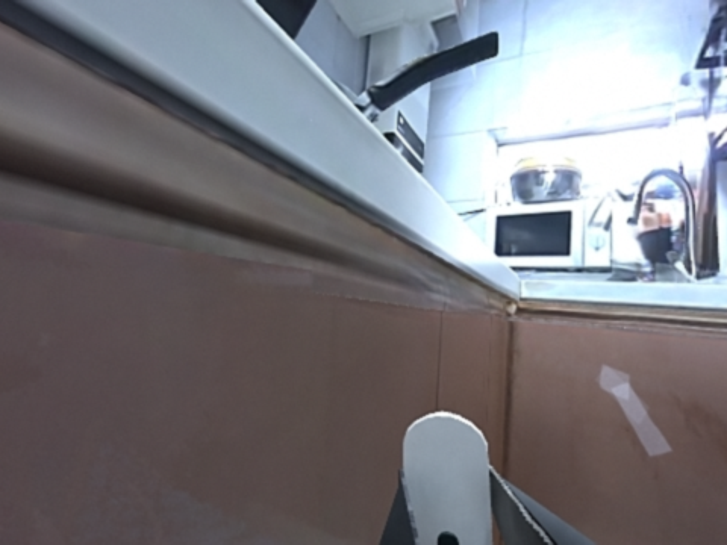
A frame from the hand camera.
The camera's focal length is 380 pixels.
Input: From the camera's point of view, is the spot at pixel (520, 518) more than 9 cm away? Answer yes or no.
Output: No
Input: What's the depth to the spot at pixel (424, 423)? Reply in plain English.
Output: It's roughly 7.3 cm from the lens.
Input: In this picture, how far from the camera is the spot at pixel (432, 535)? Reply in plain English.
Output: 7.0 cm, roughly.
Input: Under 10 cm from the camera, the spot at pixel (441, 495)? Answer yes or no.
Output: Yes
Input: Estimate how far from the lens the spot at pixel (450, 430) is. Reply in plain English.
Output: 7.1 cm or so.
